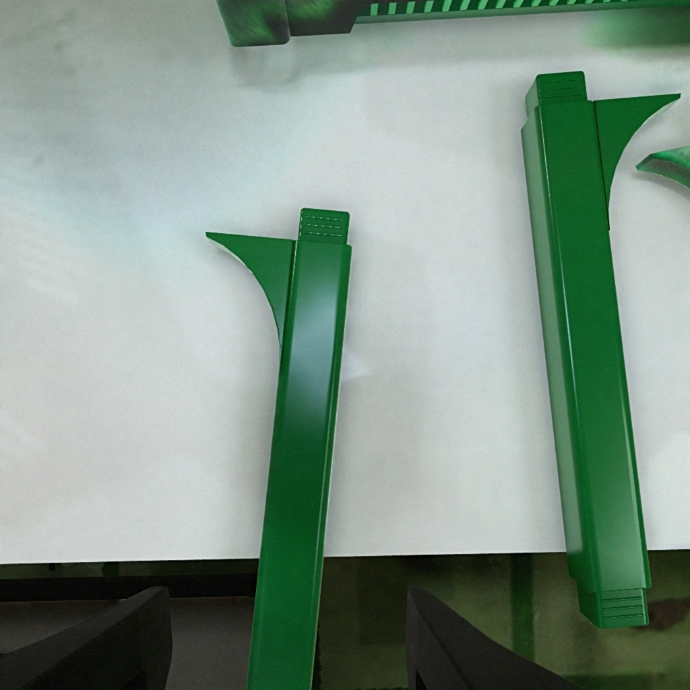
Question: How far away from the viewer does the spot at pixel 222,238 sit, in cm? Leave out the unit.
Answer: 20.1

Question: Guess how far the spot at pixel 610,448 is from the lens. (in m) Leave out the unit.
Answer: 0.195

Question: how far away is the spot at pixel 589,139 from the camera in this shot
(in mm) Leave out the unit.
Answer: 203

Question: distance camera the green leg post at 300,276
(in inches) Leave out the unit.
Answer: 7.9

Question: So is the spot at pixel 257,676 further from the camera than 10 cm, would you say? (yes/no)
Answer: Yes

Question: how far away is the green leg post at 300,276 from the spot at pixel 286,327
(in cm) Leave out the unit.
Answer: 1.6

